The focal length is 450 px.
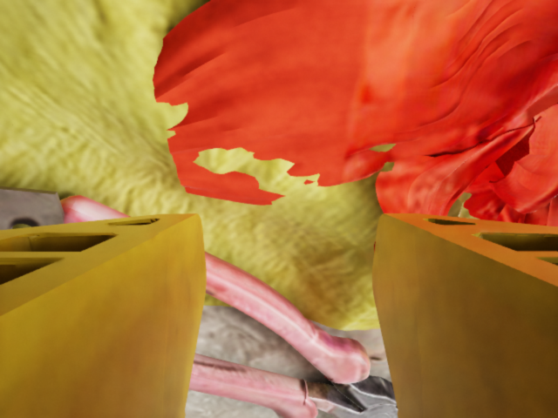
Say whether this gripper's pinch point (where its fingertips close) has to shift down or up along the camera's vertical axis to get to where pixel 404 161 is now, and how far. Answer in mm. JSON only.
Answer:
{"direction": "up", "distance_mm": 20}

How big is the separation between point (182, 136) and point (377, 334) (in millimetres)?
115

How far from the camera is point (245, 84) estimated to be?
11.4 cm

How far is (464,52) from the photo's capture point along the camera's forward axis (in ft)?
0.346

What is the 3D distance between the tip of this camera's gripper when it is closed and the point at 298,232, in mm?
79

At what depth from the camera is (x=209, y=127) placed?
4.72 inches

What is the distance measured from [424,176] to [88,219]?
0.101 metres

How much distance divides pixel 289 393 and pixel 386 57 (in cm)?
14.2

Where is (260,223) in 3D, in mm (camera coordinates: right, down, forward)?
(-6, 5, 154)

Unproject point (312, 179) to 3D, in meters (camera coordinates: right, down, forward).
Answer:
(0.010, -0.009, 0.132)

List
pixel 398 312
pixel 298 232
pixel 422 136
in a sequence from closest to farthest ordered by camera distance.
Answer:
pixel 398 312
pixel 422 136
pixel 298 232

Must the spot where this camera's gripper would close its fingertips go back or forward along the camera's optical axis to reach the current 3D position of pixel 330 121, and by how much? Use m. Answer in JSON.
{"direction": "forward", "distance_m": 0.045}

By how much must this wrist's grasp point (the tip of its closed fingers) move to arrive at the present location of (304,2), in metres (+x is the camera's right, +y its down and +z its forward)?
(0.004, -0.052, 0.024)

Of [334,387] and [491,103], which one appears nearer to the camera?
[491,103]

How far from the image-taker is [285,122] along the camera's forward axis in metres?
0.118

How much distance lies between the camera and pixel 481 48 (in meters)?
0.105

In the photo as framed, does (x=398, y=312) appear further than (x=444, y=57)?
No

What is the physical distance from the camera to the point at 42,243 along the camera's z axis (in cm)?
4.9

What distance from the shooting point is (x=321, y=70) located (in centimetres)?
10.9

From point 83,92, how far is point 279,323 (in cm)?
10.1

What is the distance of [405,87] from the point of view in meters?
0.111

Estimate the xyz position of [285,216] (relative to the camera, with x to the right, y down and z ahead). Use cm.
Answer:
(0.2, 0.2, 14.5)

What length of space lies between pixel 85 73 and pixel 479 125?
10.1 cm

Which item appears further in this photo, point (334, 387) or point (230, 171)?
point (334, 387)

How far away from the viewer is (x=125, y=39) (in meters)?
0.108

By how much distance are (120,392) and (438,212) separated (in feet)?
0.352

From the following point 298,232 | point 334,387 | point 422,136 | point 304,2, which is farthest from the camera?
point 334,387
